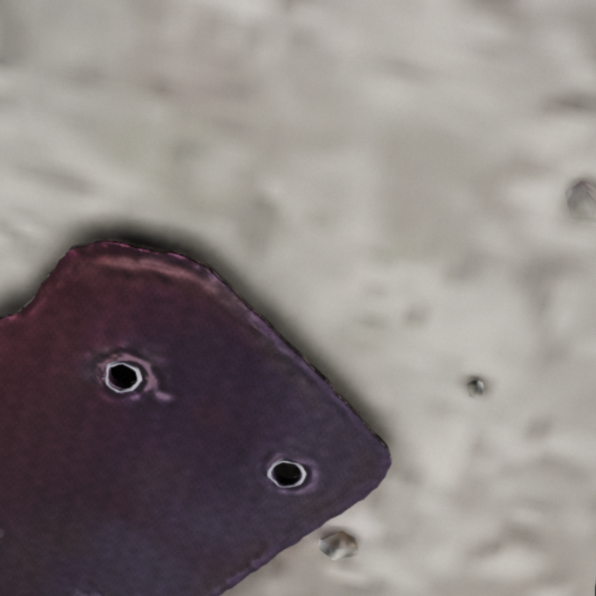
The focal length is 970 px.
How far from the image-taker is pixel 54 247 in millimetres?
351

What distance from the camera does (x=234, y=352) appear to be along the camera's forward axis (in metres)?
0.355

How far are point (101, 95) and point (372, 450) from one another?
0.165m

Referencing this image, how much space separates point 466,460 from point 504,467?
0.049 feet

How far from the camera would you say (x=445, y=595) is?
1.370 ft

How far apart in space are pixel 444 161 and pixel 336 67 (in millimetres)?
48

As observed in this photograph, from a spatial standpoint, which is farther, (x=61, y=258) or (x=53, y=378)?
(x=53, y=378)

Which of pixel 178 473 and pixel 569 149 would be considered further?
pixel 178 473

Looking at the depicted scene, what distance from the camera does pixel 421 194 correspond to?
32.8 centimetres

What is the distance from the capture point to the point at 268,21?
0.303 m

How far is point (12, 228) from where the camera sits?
0.348 meters

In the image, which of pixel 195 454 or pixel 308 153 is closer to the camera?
pixel 308 153

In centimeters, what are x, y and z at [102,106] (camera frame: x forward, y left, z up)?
(32.2, 6.6, 6.4)

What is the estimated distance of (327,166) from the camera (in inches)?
12.83

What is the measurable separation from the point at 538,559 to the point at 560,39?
21.6 centimetres

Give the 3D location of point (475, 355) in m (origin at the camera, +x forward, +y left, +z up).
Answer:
(0.358, -0.065, -0.021)

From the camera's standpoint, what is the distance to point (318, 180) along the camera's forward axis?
1.079ft
